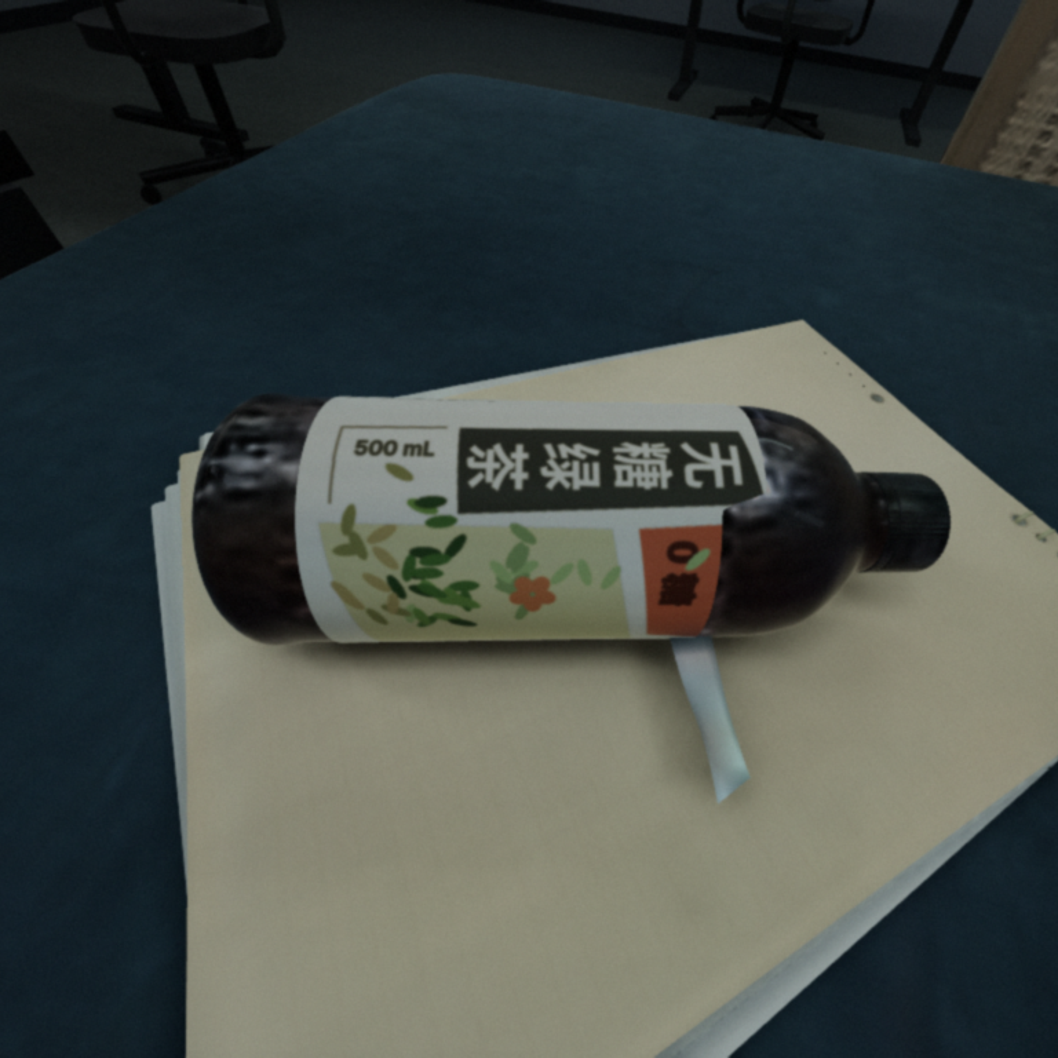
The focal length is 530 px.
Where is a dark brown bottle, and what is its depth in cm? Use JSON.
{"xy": [597, 522], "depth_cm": 11.6}
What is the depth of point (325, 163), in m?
0.375
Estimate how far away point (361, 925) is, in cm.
11.5
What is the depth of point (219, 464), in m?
0.110
